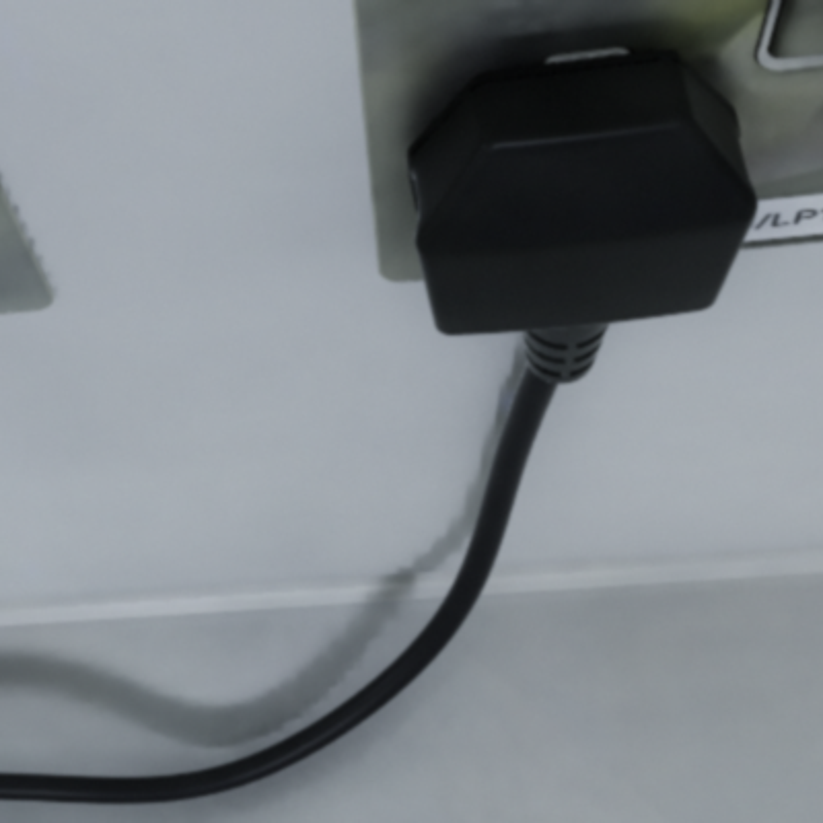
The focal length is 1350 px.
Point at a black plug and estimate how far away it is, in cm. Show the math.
Location: (630, 190)
Opposite edges: (416, 241), (756, 198)
Size in the image = √((756 - 416)² + (241 - 198)²) = 343 px
Actual size ≈ 4.9 cm
Depth = focal length × actual size / size in the image = 1350 × 4.9 / 343 = 19.3 cm
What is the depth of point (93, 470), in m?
0.320
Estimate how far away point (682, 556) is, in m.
0.375
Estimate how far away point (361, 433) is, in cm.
30.5
